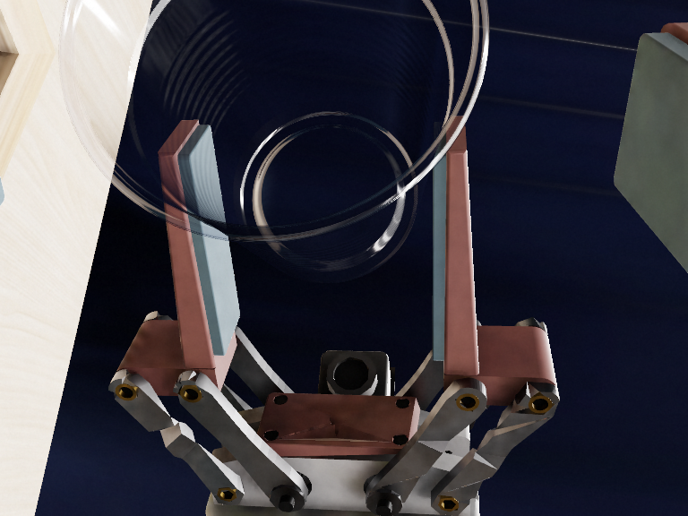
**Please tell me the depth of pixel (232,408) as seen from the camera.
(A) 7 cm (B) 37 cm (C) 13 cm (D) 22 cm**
D

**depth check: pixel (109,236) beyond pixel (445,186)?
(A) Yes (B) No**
A

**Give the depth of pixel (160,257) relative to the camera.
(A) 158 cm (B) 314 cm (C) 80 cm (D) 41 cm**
A

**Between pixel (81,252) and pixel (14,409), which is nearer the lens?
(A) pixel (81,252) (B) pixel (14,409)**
B

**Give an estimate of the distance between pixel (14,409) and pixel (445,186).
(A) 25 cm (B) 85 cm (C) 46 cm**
C

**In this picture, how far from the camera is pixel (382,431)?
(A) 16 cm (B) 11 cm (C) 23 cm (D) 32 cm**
C

